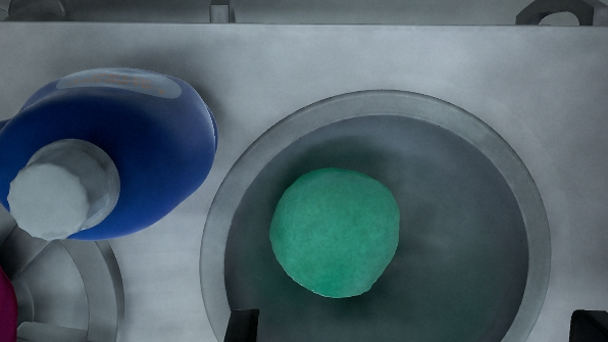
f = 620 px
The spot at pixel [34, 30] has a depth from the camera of 26.0 cm.
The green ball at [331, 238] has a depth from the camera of 29.2 cm.
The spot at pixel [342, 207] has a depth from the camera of 29.4 cm.
